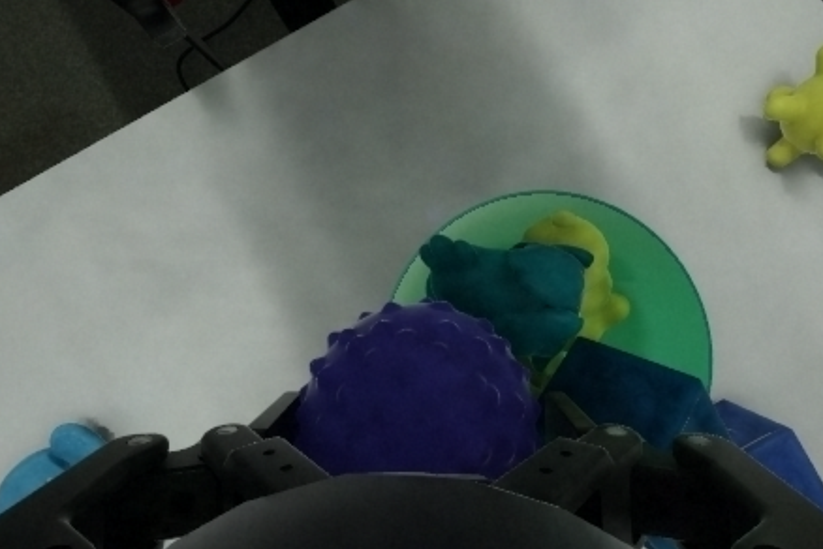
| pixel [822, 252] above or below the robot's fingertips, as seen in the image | above |
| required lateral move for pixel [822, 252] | right |
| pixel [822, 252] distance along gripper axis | 112 millimeters |
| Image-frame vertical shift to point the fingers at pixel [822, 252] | up |
